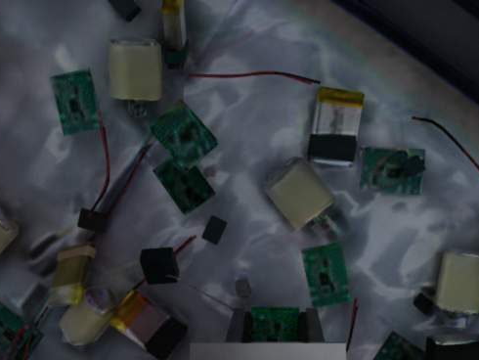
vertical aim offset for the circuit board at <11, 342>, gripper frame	down: 2.8 cm
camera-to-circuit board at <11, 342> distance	27.1 cm
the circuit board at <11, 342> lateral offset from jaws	left: 12.1 cm
